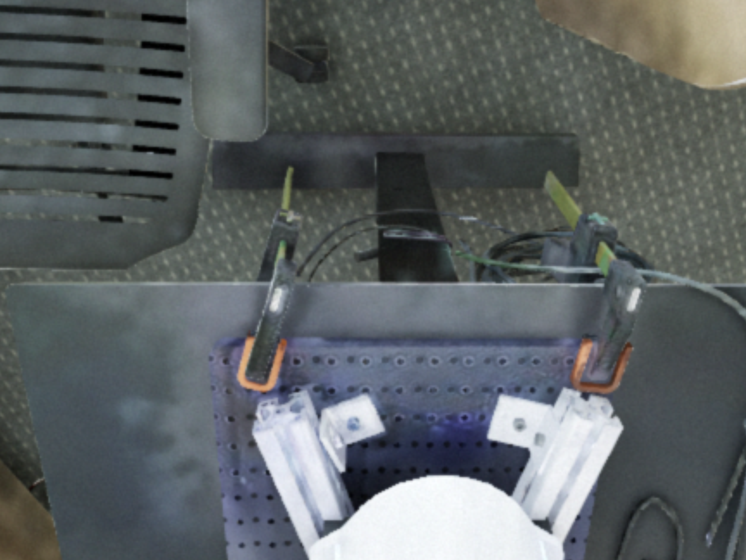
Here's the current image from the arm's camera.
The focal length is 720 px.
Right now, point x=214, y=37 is 45 centimetres from the gripper tips.
